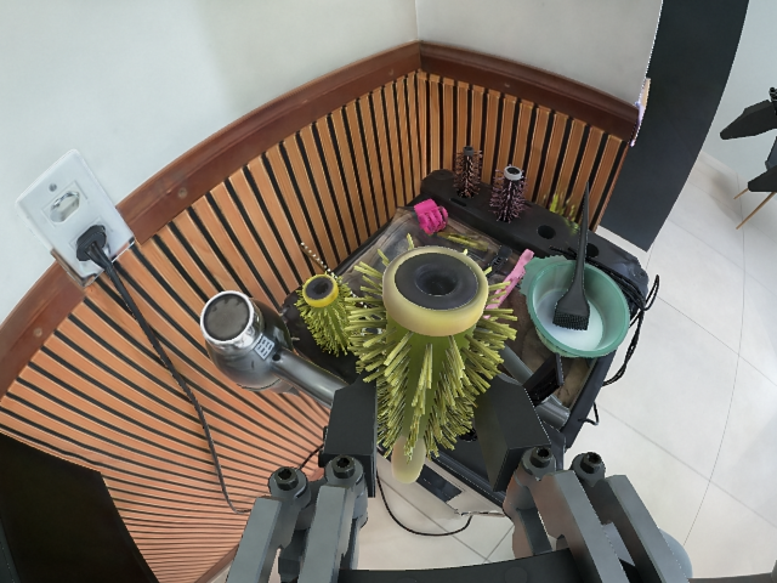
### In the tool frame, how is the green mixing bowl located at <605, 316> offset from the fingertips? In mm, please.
right 252, down 99 and forward 213

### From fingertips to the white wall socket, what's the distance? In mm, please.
325

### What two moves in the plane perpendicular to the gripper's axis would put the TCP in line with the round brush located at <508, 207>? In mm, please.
right 151 and up 3

